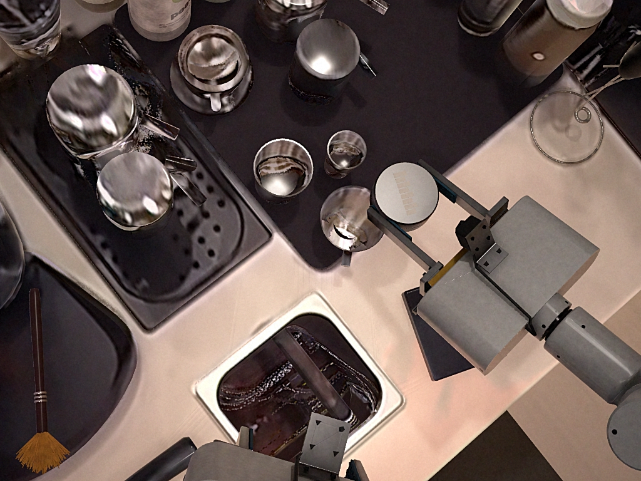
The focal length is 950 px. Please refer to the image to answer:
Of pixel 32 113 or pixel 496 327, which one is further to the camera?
pixel 32 113

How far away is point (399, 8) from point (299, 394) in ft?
1.56

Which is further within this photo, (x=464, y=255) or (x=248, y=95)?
(x=248, y=95)

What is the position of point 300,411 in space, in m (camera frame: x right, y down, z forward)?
(-0.025, 0.208, 1.153)

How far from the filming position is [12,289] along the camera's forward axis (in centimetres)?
93.1

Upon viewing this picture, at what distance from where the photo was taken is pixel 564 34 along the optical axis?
0.95 metres

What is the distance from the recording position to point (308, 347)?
46.00 inches

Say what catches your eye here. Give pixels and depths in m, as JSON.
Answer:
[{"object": "silver metal container", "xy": [124, 191], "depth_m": 0.931}, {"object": "shiny rounded container", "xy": [199, 82], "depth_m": 0.989}, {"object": "dark grey container", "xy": [312, 67], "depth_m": 0.976}]

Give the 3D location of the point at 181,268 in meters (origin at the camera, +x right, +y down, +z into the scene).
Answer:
(-0.149, 0.030, 1.010)

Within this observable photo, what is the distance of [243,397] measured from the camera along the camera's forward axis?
114.7 cm

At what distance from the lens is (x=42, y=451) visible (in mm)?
917

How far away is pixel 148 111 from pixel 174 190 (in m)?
0.09

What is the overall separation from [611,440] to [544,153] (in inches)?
16.40

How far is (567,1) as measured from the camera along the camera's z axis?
91.5 cm

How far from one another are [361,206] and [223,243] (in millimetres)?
154

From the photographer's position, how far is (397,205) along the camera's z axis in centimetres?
93.4

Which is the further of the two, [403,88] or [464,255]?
[403,88]

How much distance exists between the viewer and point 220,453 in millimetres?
587
